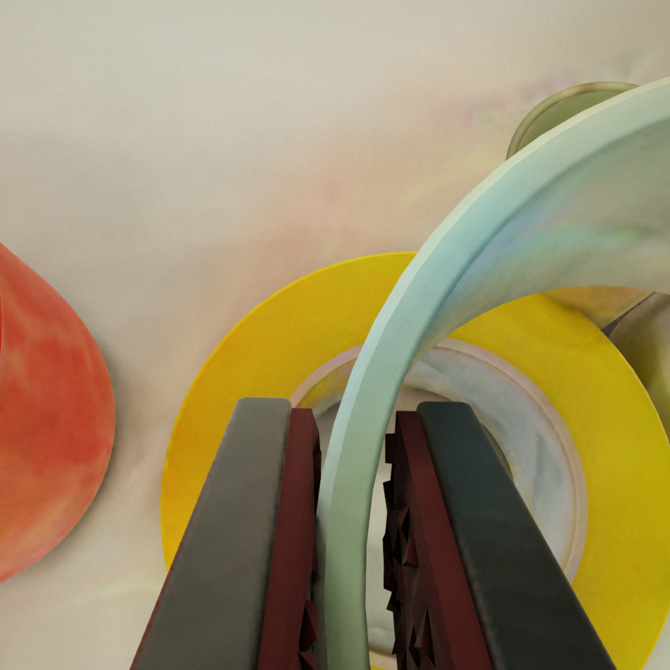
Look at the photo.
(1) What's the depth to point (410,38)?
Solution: Somewhere near 0.288 meters.
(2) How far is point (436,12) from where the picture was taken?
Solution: The depth is 0.291 meters.
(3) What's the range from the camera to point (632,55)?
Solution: 0.287 meters or so.
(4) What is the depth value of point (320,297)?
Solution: 0.198 meters, roughly.
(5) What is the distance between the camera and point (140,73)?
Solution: Somewhere near 0.281 meters.
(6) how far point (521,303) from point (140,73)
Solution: They're about 0.179 meters apart.
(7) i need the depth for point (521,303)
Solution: The depth is 0.198 meters.
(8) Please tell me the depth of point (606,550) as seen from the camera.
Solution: It's roughly 0.182 meters from the lens.
